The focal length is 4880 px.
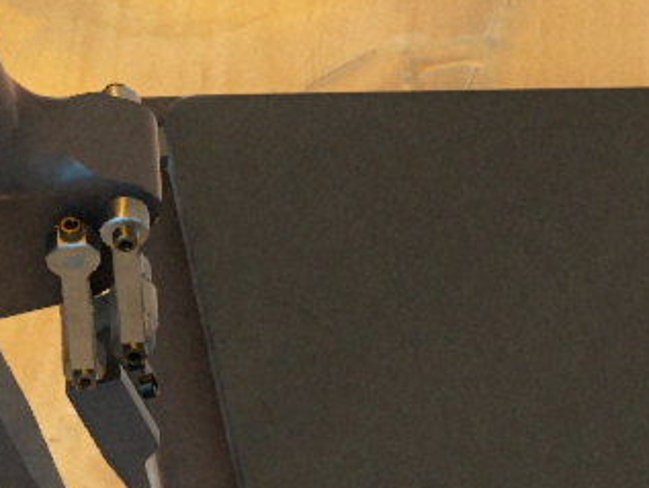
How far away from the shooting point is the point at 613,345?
117.7cm

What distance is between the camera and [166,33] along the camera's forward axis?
1311 millimetres

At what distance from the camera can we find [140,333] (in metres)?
1.019

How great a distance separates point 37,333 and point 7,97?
23.3cm

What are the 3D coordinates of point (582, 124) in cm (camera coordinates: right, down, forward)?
(6.6, -3.1, 124.6)

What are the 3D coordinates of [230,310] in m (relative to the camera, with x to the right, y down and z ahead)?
(-0.023, 0.016, 1.173)

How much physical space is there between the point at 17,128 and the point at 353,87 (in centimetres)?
32.0

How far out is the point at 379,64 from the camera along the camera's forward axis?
1307mm

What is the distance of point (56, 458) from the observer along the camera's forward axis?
1.174 metres

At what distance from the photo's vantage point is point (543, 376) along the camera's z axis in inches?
45.88

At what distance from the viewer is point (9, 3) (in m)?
1.317

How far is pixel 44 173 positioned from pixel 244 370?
0.578ft

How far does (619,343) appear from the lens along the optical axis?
1178mm

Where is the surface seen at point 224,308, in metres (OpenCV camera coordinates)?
(-0.024, 0.015, 1.173)

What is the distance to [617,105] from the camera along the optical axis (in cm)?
125.3
